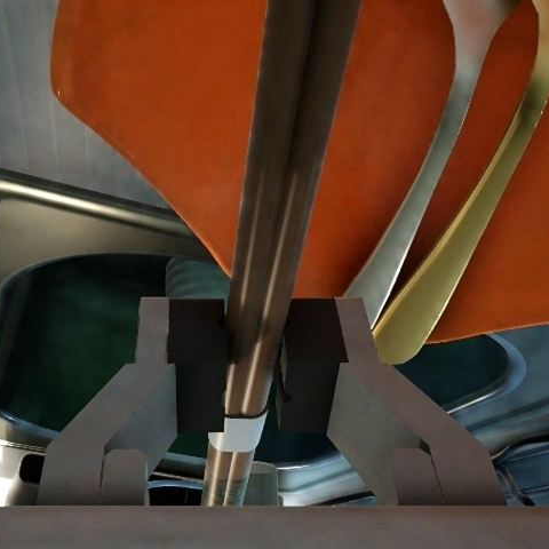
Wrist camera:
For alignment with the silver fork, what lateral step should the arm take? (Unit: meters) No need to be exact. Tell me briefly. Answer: About 0.04 metres right.
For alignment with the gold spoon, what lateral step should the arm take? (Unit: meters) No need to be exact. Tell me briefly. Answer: About 0.05 metres right.
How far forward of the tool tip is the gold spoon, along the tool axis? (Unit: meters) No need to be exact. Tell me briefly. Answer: Close to 0.05 metres.
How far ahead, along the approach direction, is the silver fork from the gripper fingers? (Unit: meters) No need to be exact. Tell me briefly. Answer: 0.05 metres more.
